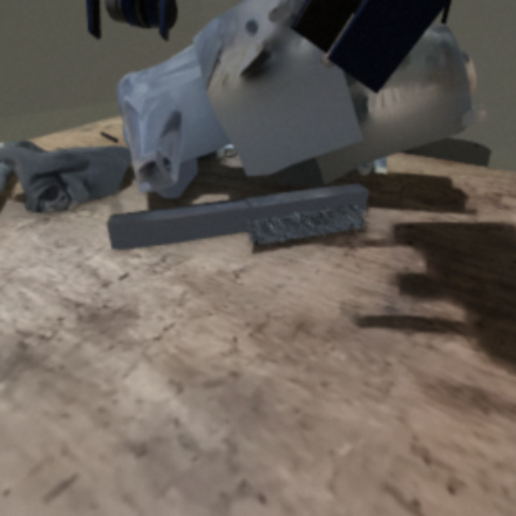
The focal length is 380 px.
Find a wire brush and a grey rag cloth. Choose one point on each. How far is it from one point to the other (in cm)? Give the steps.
Wire brush: pixel (284, 214), depth ≈ 32.0 cm
Grey rag cloth: pixel (60, 188), depth ≈ 34.5 cm
Gap in the image plane ≈ 20.3 cm
Depth gap = 34.5 - 32.0 = 2.5 cm
Total distance = sqrt(gap in the image plane^2 + depth gap^2) = sqrt(20.3^2 + 2.5^2) = 20.5 cm
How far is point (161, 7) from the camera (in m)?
0.496
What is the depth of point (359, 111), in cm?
31.4
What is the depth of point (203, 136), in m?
0.350
